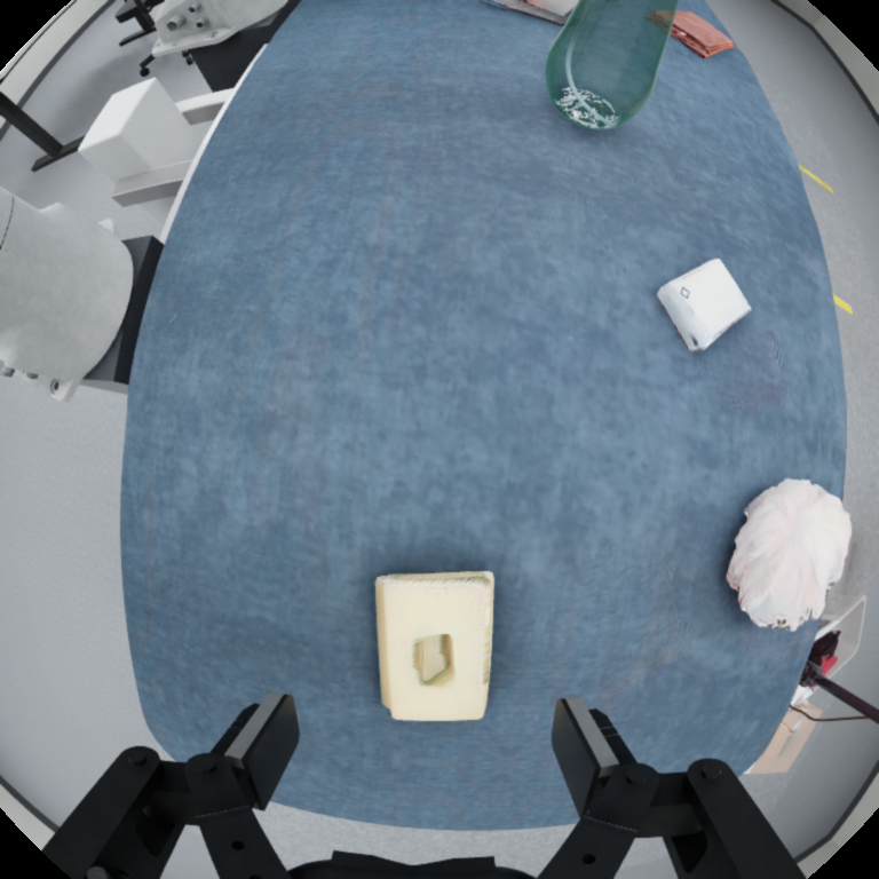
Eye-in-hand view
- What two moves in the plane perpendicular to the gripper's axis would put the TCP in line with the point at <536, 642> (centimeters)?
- Right by 7.5cm, down by 5.0cm.
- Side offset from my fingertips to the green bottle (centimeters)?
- Right by 13.8cm.
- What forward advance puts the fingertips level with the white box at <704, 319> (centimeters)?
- 12.8cm.
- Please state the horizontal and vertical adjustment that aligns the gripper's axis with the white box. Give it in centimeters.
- Right by 20.6cm, up by 18.8cm.
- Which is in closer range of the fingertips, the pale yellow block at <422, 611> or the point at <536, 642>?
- The pale yellow block.
